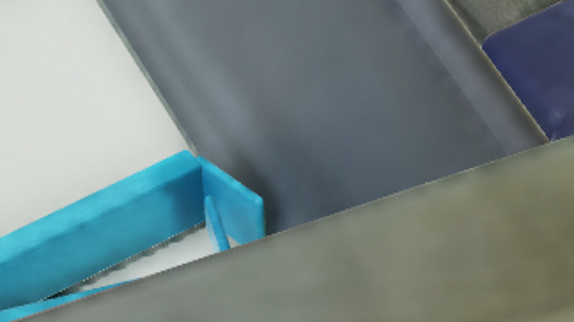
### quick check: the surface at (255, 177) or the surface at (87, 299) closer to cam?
The surface at (87, 299).

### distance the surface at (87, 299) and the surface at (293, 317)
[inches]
0.6 inches.

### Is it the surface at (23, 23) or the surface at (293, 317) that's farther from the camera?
The surface at (23, 23).

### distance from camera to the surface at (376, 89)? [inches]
18.7 inches.

